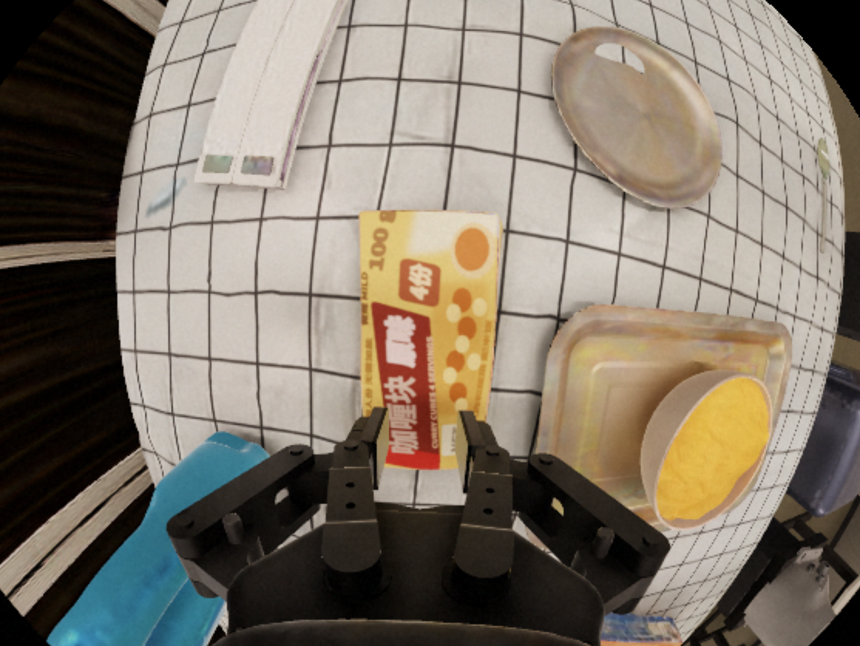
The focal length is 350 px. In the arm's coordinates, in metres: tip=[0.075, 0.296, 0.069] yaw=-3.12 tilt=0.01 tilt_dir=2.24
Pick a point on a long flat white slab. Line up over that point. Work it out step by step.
Long flat white slab: pixel (275, 37)
Spot straight below the gripper: (423, 404)
Gap right in the picture: about -0.098 m
Gap up in the picture: about 0.229 m
Picture right, in the arm's axes = (cos(yaw), sin(yaw)) = (cos(-3.12), sin(-3.12)) = (-1.000, -0.022)
Picture up, in the arm's axes = (-sin(yaw), cos(yaw)) = (0.022, -1.000)
Move = gap right * picture right + gap up * picture up = -0.098 * (-1.000, -0.022) + 0.229 * (0.022, -1.000) = (0.103, -0.227) m
New position = tip + move = (0.075, 0.296) + (0.103, -0.227) = (0.178, 0.069) m
Length of the move = sqrt(0.103^2 + (-0.227)^2) = 0.249 m
Lined up before the move (within 0.02 m)? 0.249 >= 0.02, so no
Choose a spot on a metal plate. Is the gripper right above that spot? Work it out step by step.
Metal plate: pixel (615, 108)
Spot straight below the gripper: (423, 404)
Gap right in the picture: about 0.117 m
Gap up in the picture: about 0.193 m
Picture right, in the arm's axes = (cos(yaw), sin(yaw)) = (cos(-3.12), sin(-3.12)) = (-1.000, -0.022)
Picture up, in the arm's axes = (-sin(yaw), cos(yaw)) = (0.022, -1.000)
Move = gap right * picture right + gap up * picture up = 0.117 * (-1.000, -0.022) + 0.193 * (0.022, -1.000) = (-0.113, -0.196) m
New position = tip + move = (0.075, 0.296) + (-0.113, -0.196) = (-0.038, 0.100) m
Length of the move = sqrt((-0.113)^2 + (-0.196)^2) = 0.226 m
Lined up (within 0.02 m)? 0.226 >= 0.02, so no
